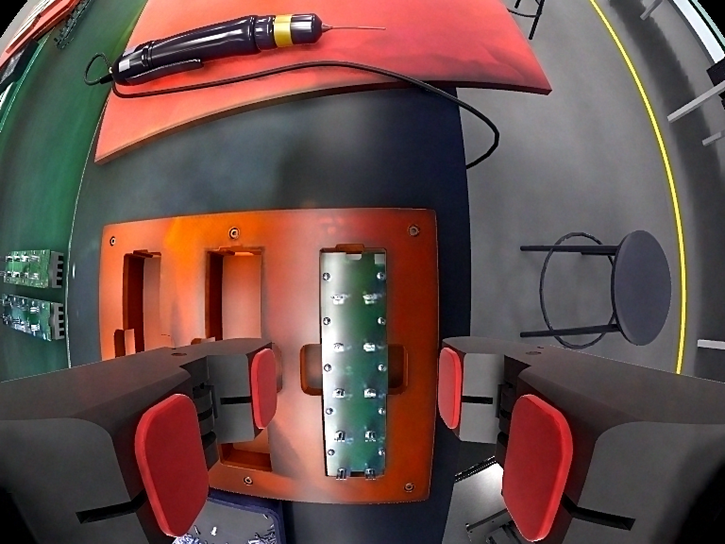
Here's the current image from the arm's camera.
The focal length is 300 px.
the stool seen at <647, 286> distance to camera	52.4cm
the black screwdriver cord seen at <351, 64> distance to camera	21.6cm
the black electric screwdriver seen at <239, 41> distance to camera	19.2cm
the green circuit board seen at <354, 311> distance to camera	18.9cm
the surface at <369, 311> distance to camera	18.9cm
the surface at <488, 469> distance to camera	53.6cm
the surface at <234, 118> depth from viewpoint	22.9cm
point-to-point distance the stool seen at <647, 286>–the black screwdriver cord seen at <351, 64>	84.5cm
